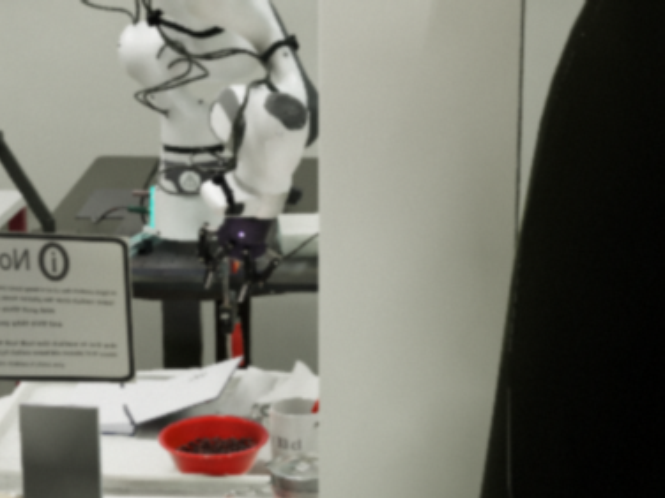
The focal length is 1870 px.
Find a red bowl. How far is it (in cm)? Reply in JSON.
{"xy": [234, 428], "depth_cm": 281.7}
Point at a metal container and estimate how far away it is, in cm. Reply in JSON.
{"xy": [294, 484], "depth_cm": 250.6}
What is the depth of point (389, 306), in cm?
162.4
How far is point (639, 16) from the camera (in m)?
1.441
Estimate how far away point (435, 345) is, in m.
1.628
